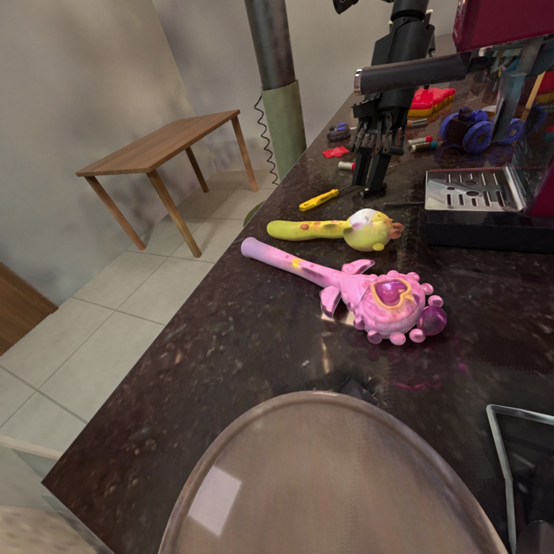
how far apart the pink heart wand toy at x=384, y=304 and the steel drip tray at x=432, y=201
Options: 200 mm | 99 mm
200 mm
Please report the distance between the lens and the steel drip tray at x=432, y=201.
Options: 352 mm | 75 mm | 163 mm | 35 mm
352 mm
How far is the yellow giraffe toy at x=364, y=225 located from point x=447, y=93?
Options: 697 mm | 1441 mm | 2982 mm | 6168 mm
697 mm
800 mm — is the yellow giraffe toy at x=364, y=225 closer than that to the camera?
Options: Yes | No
Yes
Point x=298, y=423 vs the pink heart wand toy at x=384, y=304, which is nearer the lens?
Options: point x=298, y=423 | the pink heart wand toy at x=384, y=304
point x=298, y=423
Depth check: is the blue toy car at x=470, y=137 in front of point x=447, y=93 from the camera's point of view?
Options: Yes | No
Yes
